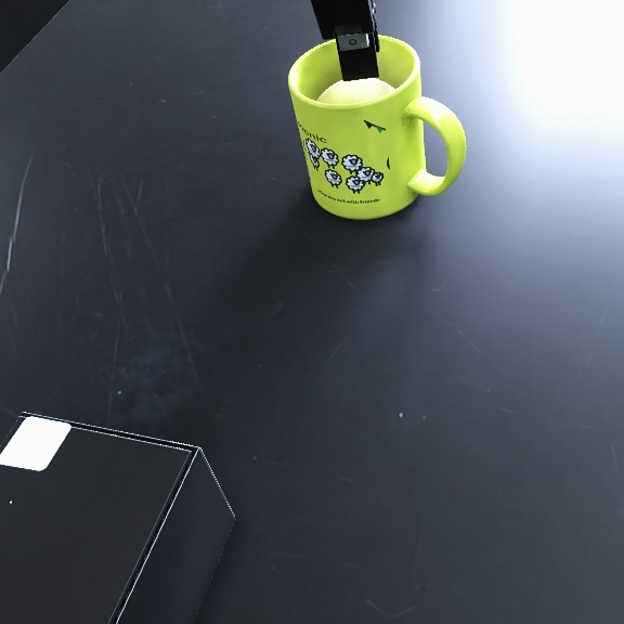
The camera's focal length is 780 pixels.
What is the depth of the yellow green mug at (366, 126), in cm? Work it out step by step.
Actual size ≈ 9.9 cm
Endpoints: (302, 141), (447, 108)
Apparent size = √((447 − 302)² + (141 − 108)²) = 149 px
Depth = focal length × actual size ÷ apparent size = 780 × 9.9 ÷ 149 = 51.8 cm
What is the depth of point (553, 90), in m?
0.623
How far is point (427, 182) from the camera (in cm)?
53.9
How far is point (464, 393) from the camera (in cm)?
44.3
